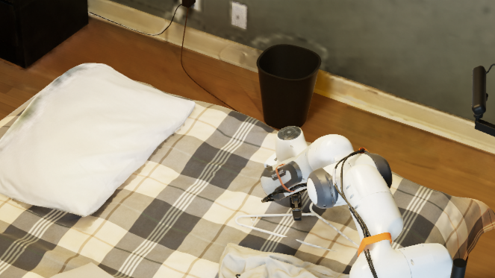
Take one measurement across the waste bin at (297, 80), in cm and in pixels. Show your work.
Physical span ≈ 22.3 cm
Edges: (259, 80), (312, 93)
Apparent span = √((312 − 259)² + (93 − 80)²) = 55 px
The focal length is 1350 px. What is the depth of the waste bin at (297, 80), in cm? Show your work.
Distance = focal length × physical span / apparent span = 1350 × 22.3 / 55 = 547.4 cm
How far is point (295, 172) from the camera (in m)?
3.564
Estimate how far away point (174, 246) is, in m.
3.953
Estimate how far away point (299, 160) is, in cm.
355.7
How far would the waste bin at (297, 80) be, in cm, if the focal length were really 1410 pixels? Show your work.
Distance = focal length × physical span / apparent span = 1410 × 22.3 / 55 = 571.7 cm
